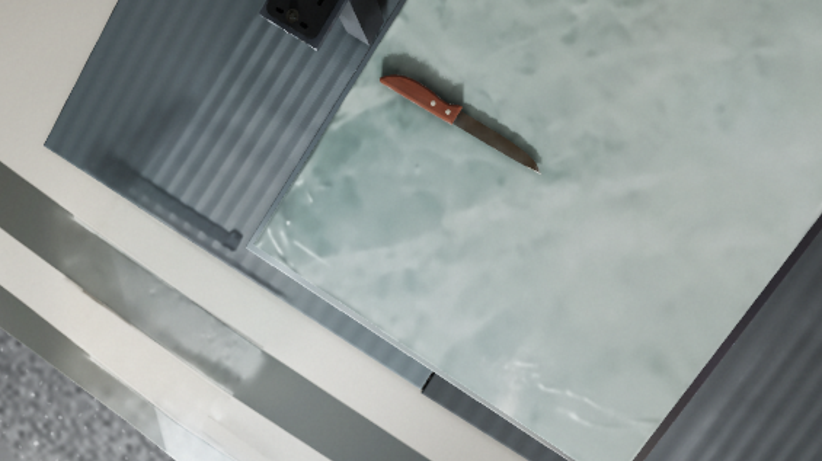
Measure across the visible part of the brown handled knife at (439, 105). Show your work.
Actual size ≈ 19.3 cm
Edge pixels: (386, 75), (532, 158)
Size in the image = √((532 - 386)² + (158 - 75)²) = 168 px
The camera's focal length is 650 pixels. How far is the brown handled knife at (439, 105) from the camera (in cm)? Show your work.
Distance from the camera = focal length × actual size / size in the image = 650 × 19.3 / 168 = 74.7 cm
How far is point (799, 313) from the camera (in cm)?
99.3
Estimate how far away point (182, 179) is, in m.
1.15
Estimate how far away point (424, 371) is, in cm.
109.1
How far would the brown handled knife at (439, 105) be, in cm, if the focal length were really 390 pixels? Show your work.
Distance from the camera = focal length × actual size / size in the image = 390 × 19.3 / 168 = 44.8 cm
